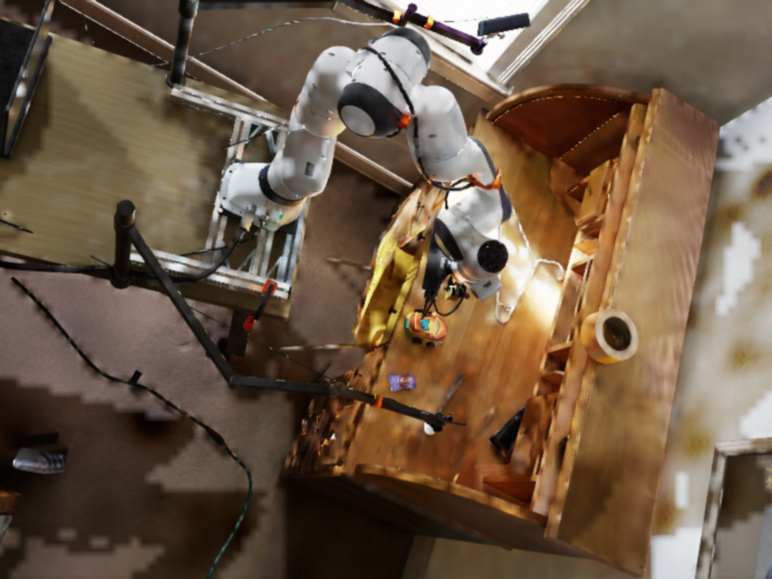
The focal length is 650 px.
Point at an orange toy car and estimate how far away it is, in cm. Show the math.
Location: (426, 330)
Edge pixels: (404, 325), (447, 332)
Size in the image = sqrt((447 - 404)^2 + (332 - 325)^2) = 44 px
Real size: about 12.0 cm
Distance = focal length * real size / size in the image = 650 * 12.0 / 44 = 177.3 cm
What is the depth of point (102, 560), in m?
2.03
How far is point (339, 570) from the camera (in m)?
2.26
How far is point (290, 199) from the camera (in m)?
1.61
